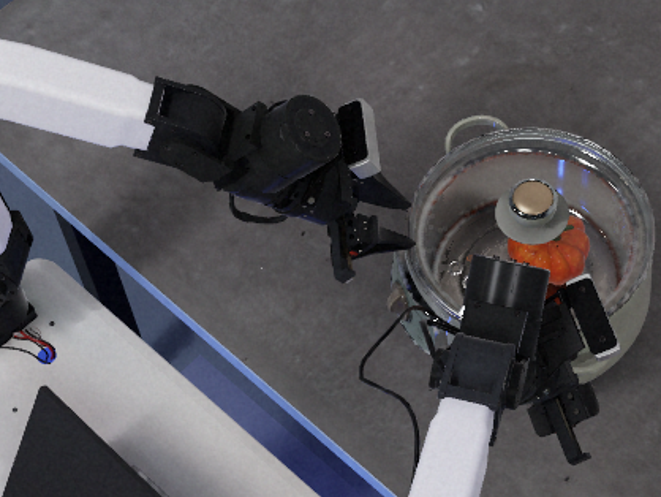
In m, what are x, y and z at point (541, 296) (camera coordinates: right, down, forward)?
(0.162, 0.037, 1.266)

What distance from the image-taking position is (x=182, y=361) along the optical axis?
8.351 feet

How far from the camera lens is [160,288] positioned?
1732 mm

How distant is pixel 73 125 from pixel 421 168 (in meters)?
0.512

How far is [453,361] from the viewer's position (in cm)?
119.1

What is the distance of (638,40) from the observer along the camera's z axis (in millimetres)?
1857

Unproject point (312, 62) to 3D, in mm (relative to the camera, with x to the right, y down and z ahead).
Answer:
(-21, -211, 1875)

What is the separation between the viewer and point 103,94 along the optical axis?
4.462 ft

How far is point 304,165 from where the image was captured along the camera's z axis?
4.488 feet

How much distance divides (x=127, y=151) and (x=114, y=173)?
31 mm

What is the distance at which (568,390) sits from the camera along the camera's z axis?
4.400ft

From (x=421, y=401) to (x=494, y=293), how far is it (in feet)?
1.329

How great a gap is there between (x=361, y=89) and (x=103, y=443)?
56.6 cm

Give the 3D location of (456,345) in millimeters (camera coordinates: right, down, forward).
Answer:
(91, 71, 1199)

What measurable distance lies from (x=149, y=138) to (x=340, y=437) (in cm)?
40.0

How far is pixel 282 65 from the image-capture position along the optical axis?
6.155ft

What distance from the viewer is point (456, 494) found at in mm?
1132
